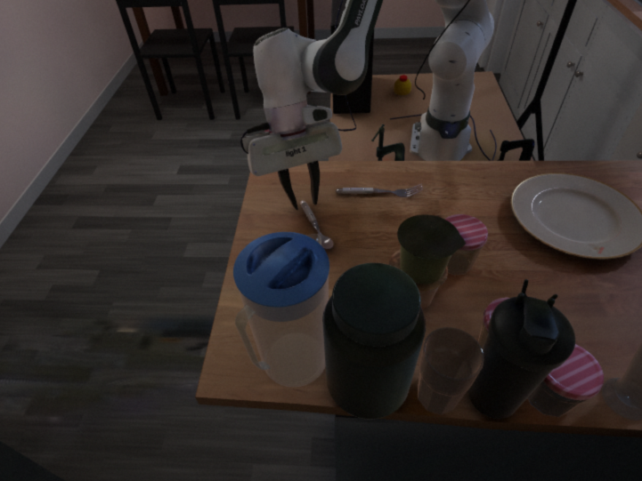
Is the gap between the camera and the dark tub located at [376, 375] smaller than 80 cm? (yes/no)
yes

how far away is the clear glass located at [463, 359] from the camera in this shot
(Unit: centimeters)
Looks like 63.0 cm.

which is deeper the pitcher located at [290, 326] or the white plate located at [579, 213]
the white plate

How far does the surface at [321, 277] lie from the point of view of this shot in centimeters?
Estimated at 53.6 cm.

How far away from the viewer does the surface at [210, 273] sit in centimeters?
Estimated at 203.9 cm.

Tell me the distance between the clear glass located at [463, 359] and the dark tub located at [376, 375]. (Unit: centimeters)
Close to 16.4 cm.

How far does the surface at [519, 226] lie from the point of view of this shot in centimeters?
The depth is 92.3 cm.

